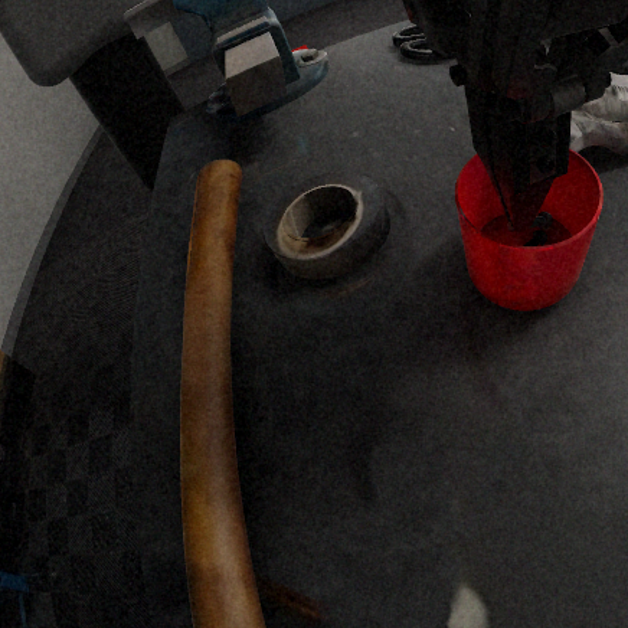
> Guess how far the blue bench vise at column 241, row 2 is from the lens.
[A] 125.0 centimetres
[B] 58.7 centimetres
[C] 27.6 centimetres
[C]
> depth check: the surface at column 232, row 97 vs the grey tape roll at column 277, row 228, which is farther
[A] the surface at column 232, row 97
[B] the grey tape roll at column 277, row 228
[A]
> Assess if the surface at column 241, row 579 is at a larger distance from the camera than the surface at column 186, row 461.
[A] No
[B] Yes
[A]
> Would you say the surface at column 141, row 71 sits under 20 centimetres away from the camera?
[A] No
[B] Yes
[A]
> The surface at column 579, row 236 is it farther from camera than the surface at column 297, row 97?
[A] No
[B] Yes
[A]
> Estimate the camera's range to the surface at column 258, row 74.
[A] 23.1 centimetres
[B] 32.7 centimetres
[A]
